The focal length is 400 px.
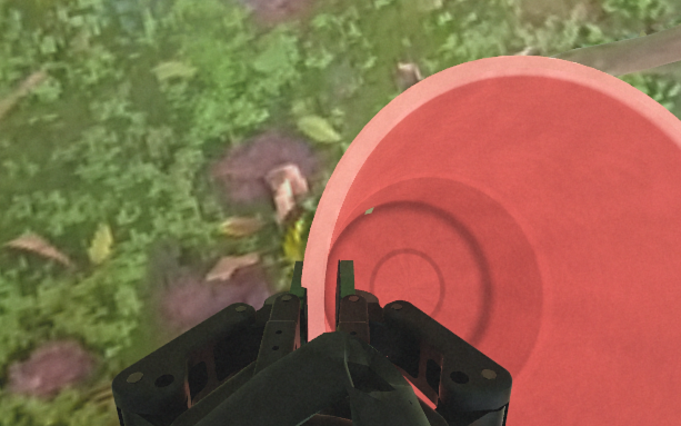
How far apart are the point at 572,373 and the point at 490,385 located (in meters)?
0.26

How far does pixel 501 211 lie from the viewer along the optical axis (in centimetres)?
40.5

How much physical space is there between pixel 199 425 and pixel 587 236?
35.3 cm

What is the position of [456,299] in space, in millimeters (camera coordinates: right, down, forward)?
(135, 101, 464)

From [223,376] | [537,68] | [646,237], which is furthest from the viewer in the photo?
[646,237]

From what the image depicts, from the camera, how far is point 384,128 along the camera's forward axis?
8.20 inches

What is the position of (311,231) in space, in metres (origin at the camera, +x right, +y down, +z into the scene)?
(-0.014, 0.009, 0.194)

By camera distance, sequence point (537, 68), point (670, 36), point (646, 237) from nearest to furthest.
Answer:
point (537, 68)
point (646, 237)
point (670, 36)

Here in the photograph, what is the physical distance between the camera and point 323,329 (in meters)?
0.19

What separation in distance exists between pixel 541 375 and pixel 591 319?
6.6cm

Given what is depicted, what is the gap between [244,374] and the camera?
0.14 m

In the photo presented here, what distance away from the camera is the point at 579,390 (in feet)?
1.03

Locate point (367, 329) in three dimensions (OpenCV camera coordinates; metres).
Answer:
(0.010, 0.043, 0.148)

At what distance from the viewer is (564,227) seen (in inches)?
13.87

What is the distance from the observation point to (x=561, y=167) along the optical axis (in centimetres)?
31.5

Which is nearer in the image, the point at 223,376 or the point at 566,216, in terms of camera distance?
the point at 223,376

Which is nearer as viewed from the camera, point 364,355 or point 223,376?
point 364,355

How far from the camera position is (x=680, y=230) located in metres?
0.27

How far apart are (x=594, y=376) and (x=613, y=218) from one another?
12.4cm

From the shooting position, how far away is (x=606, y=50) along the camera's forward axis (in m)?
0.47

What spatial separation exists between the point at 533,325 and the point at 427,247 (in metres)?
0.14

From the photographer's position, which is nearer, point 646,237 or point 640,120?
point 640,120

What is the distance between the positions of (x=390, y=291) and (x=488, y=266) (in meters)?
0.12
